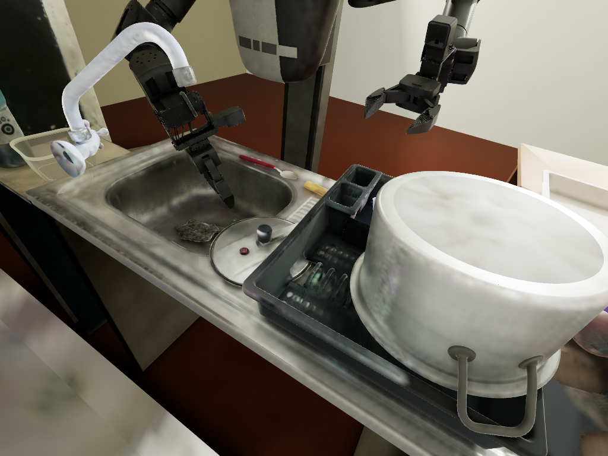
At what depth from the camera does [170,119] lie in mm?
597

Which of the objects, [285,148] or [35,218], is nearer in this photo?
[35,218]

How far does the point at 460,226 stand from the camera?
12.77 inches

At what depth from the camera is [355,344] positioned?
1.164 feet

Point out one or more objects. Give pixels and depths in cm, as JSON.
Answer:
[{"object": "large metal pot", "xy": [442, 277], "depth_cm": 27.2}, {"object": "white tap spout", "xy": [176, 54], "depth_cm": 33.3}]

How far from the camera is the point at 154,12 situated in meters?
0.761

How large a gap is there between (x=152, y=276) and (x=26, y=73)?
70.0 cm

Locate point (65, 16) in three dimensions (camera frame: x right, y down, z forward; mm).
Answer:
(-629, -557, 765)

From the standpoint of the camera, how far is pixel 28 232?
88.9 centimetres

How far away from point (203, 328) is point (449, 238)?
1.263 meters

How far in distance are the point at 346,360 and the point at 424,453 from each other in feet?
0.435

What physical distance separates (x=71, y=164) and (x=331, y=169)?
2237 millimetres

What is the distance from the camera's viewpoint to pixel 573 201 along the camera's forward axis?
937mm

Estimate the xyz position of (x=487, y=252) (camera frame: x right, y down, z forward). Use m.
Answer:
(0.184, 0.024, 0.290)

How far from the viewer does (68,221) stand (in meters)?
0.580

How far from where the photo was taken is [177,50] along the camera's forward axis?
333 millimetres

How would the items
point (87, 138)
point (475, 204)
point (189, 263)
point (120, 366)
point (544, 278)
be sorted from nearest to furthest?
point (544, 278), point (475, 204), point (87, 138), point (189, 263), point (120, 366)
